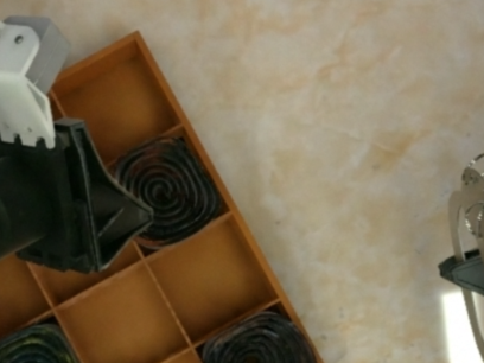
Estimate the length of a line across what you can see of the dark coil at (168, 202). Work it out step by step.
Physical span ≈ 8.7 cm
Edge pixels: (139, 144), (187, 239)
Span in pixels = √((187 - 139)² + (239 - 144)²) = 106 px
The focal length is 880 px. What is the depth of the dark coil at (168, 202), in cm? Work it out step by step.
Distance from the camera = focal length × physical span / span in pixels = 880 × 8.7 / 106 = 72.2 cm
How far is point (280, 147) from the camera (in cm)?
78.9
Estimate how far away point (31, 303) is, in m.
0.783
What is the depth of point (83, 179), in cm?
54.5
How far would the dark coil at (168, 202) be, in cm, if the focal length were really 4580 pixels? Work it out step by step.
Distance from the camera = focal length × physical span / span in pixels = 4580 × 8.7 / 106 = 375.9 cm
